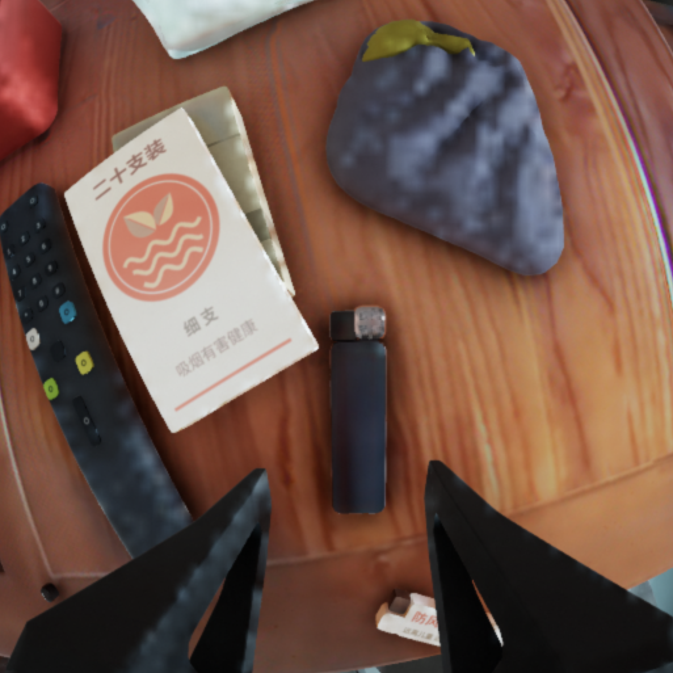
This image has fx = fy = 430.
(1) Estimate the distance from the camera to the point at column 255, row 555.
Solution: The point at column 255, row 555 sits about 9.3 centimeters away.
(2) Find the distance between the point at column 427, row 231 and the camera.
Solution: The camera is 15.8 centimeters from the point at column 427, row 231.
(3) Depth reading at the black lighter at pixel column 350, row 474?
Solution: Approximately 15.2 centimeters.
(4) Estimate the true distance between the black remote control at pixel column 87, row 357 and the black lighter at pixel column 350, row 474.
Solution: ~11.4 centimeters
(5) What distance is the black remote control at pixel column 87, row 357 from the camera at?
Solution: Roughly 15.2 centimeters.
